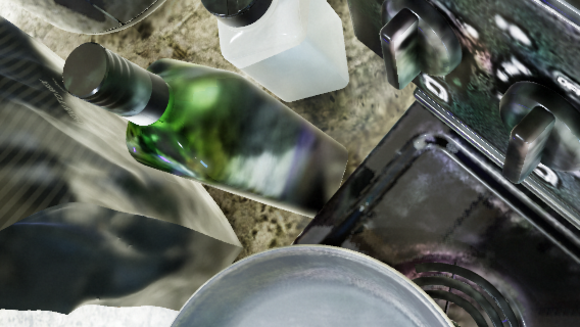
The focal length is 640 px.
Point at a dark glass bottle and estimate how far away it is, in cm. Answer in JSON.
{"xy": [196, 145], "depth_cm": 39.1}
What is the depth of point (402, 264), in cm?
52.3
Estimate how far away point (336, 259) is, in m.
0.488
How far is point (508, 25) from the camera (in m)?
0.251
